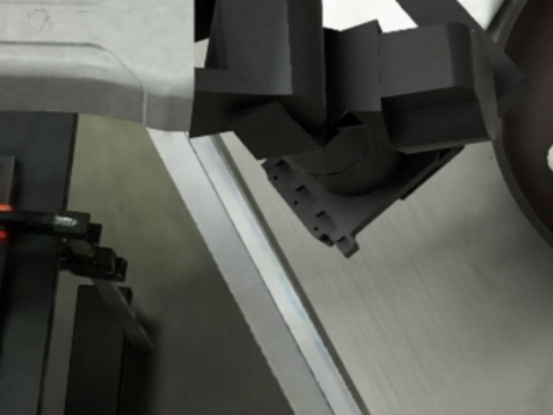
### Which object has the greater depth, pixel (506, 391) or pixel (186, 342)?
pixel (186, 342)

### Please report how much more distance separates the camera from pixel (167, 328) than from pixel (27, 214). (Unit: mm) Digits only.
950

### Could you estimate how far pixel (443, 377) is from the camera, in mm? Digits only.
1117

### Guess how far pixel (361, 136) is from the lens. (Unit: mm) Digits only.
827

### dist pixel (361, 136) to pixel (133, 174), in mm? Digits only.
1369

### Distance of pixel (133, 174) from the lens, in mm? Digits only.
2175

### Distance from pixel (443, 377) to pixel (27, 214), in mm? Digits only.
319

